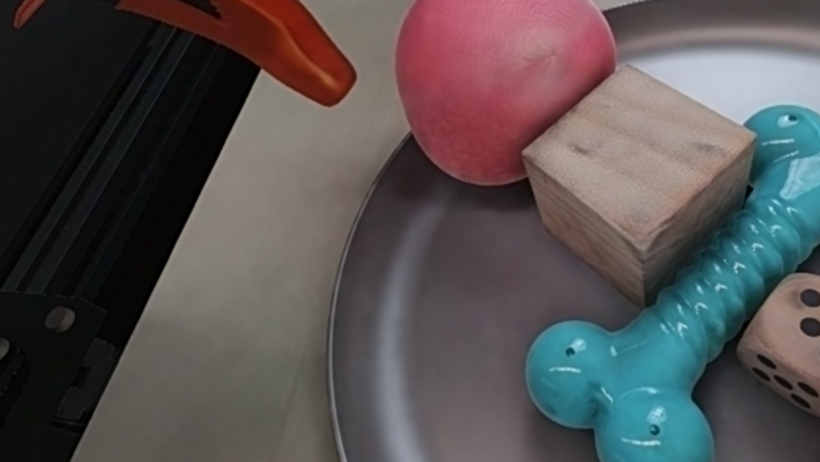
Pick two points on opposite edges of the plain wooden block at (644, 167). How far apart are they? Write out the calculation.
Real size ≈ 6.6 cm
Endpoints: (568, 250), (703, 104)
Size in pixels = √((703 − 568)² + (250 − 104)²) = 199 px
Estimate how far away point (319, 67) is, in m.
0.161
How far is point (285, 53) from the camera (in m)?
0.159
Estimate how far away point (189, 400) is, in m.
0.231
